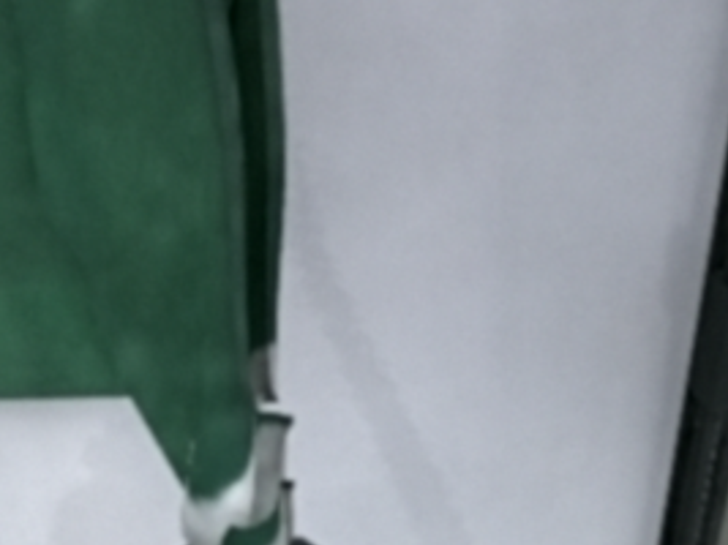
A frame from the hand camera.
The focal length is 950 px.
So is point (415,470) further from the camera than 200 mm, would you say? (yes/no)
Yes
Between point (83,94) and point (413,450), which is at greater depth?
point (413,450)
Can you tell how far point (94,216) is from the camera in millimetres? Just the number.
225
